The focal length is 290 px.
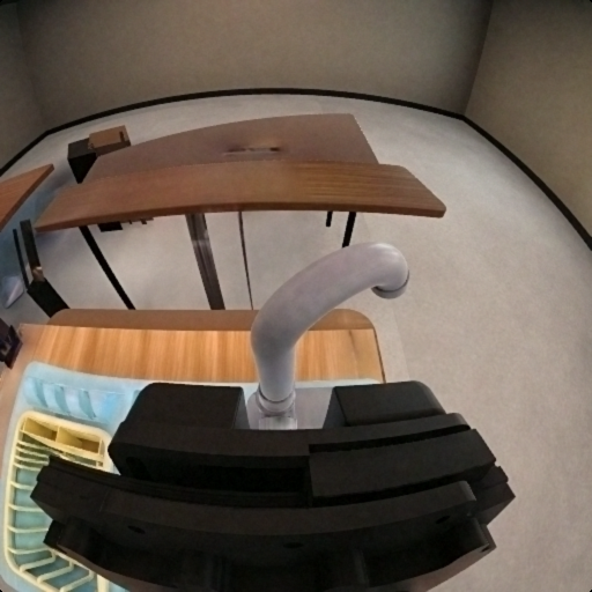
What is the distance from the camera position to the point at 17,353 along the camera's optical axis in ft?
0.999

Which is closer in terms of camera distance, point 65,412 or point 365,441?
point 365,441

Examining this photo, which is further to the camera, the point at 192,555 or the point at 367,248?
the point at 367,248

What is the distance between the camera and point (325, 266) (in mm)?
103

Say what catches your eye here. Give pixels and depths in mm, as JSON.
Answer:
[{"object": "gray toy faucet spout", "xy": [276, 357], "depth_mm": 112}, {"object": "yellow dish rack", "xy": [76, 442], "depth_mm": 205}, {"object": "dark blue clamp", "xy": [14, 342], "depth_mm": 307}]

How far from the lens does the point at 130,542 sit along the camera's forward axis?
0.026 m

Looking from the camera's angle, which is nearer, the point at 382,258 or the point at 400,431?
the point at 400,431

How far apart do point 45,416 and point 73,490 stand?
0.898 feet

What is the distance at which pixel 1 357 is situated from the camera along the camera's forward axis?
269mm

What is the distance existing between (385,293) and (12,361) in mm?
532

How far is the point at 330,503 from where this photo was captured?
0.100 feet

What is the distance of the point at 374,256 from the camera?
0.108 m

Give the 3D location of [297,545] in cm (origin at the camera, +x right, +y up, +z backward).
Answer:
(0.0, -3.1, -2.6)

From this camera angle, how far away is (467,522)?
2.8cm

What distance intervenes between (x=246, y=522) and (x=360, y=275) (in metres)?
0.091

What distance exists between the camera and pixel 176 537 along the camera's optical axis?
24 mm

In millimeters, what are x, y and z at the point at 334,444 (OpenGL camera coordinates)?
(5, -21, -37)
